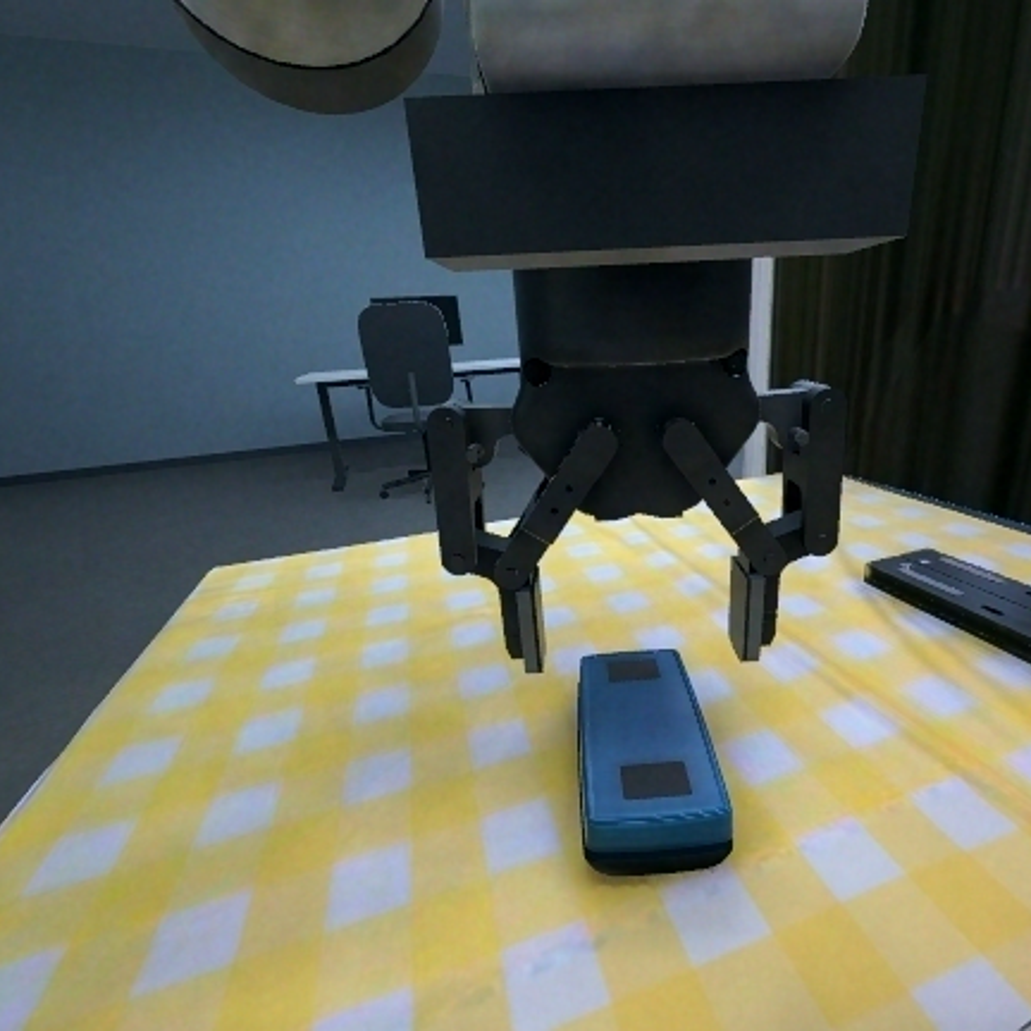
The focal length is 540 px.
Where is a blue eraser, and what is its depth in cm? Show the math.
Pixel: (626, 731)
Edge pixels: (577, 767), (715, 757)
Size in pixels = sqrt((715 - 577)^2 + (767 - 757)^2) = 138 px
Real size: about 5.7 cm
Distance = focal length * real size / size in pixels = 540 * 5.7 / 138 = 22.3 cm
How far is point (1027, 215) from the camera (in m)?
0.73
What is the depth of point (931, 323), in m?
0.83
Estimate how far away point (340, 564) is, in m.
0.49
